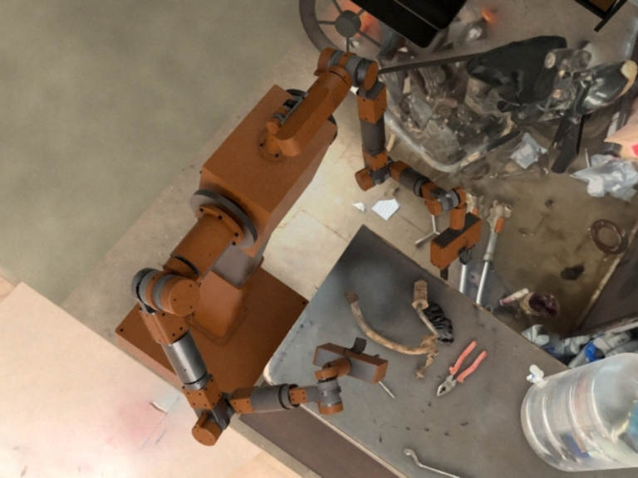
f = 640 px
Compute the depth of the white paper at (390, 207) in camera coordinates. About 3.26 meters
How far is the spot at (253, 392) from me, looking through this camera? About 1.45 meters
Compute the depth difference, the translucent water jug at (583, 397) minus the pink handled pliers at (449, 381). About -0.28 meters
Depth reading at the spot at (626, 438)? About 1.49 meters
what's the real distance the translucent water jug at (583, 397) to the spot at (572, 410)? About 0.06 meters
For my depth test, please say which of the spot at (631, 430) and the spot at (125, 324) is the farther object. The spot at (125, 324)
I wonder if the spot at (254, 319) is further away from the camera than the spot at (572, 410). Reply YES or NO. YES
